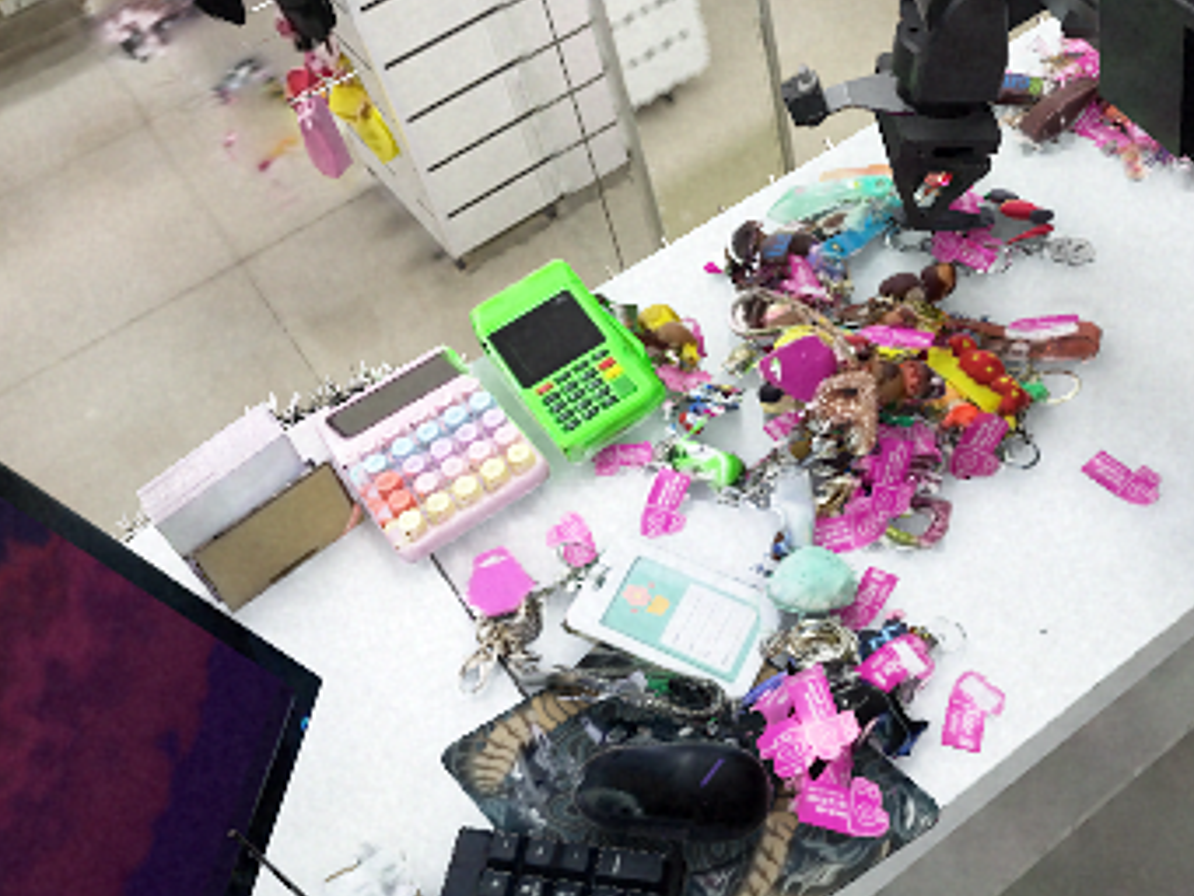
the black mouse located at [688, 799] len - 10.5 cm.
the pink calculator located at [435, 491] real width - 11.1 cm.
camera-to-pink calculator located at [435, 491] distance - 81.0 cm.
true width of the black mouse located at [688, 799] - 4.8 cm.
